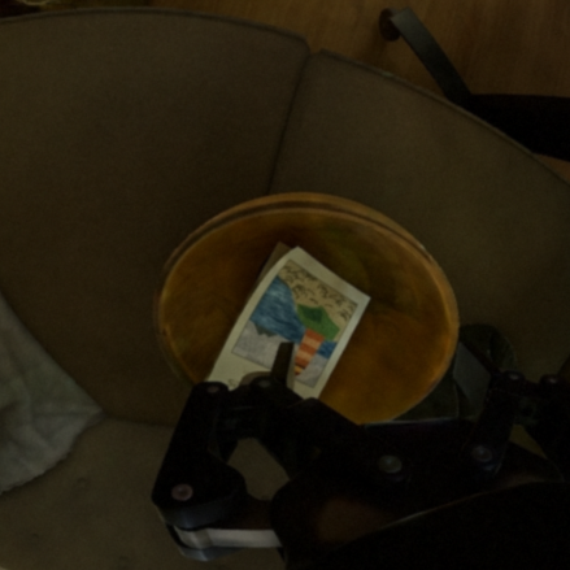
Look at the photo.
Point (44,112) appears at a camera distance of 24.0 cm.
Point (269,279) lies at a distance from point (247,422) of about 19.9 cm.
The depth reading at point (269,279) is 30.3 cm.
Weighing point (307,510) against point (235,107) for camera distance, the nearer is point (307,510).
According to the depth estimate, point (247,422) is 11.2 cm from the camera.
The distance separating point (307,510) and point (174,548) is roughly 50.3 cm.
